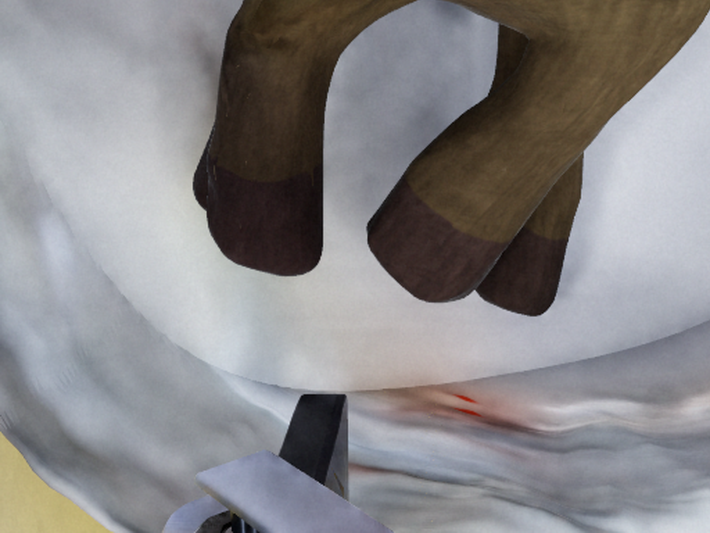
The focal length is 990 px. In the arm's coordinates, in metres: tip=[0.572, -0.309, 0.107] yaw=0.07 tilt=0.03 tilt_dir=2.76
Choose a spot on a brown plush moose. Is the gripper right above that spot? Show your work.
Brown plush moose: at (578, 38)
Going straight down, the gripper lands at: (555, 266)
Offset right in the image ≈ -0.001 m
Offset up in the image ≈ 0.060 m
Image right, in the arm's axes = (cos(yaw), sin(yaw)) = (cos(0.07), sin(0.07)) = (0.998, 0.070)
Image up, in the arm's axes = (-sin(yaw), cos(yaw)) = (-0.070, 0.998)
Move = offset right * image right + offset up * image up = -0.001 * (0.998, 0.070) + 0.060 * (-0.070, 0.998) = (-0.005, 0.060) m
Goal = tip + move = (0.572, -0.309) + (-0.005, 0.060) = (0.567, -0.249) m
Length of the move = sqrt((-0.005)^2 + 0.060^2) = 0.060 m
Lined up (within 0.02 m)? 0.060 >= 0.02, so no
